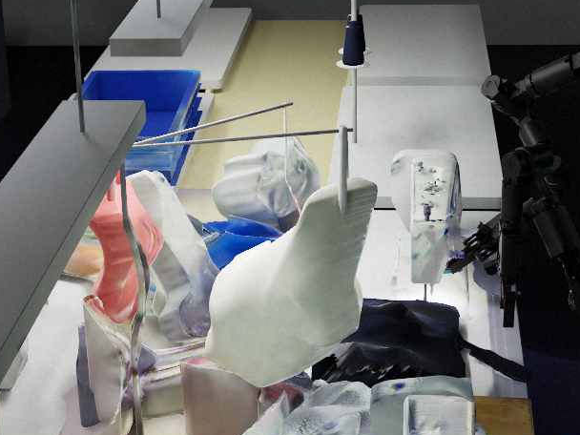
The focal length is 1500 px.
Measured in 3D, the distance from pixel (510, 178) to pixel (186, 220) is 86 cm.
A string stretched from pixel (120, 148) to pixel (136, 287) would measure 100 cm.
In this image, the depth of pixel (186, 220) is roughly 366 cm.
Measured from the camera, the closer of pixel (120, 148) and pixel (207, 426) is pixel (120, 148).
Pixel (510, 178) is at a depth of 321 cm.
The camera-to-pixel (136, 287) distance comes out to 324 cm.
